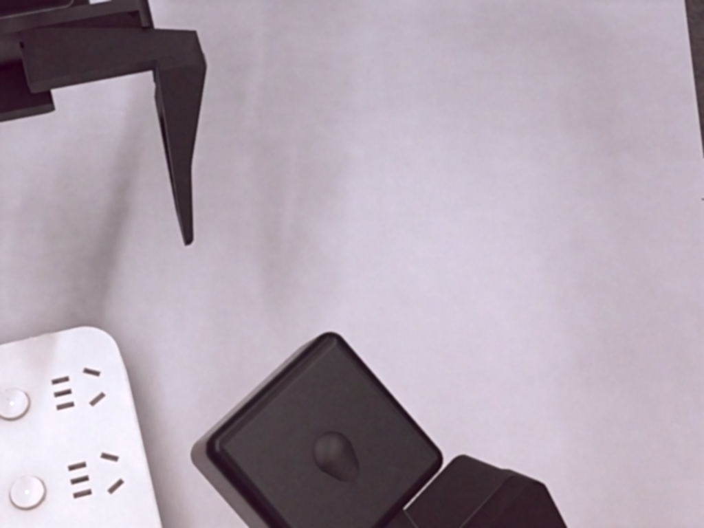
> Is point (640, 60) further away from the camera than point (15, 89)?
yes
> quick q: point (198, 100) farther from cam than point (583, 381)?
no
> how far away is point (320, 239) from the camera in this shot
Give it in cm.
59.8 cm, roughly.
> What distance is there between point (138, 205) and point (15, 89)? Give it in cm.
Estimated: 11.5 cm.
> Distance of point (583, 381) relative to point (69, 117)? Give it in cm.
It comes to 30.7 cm.
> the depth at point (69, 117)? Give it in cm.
Approximately 62.5 cm.
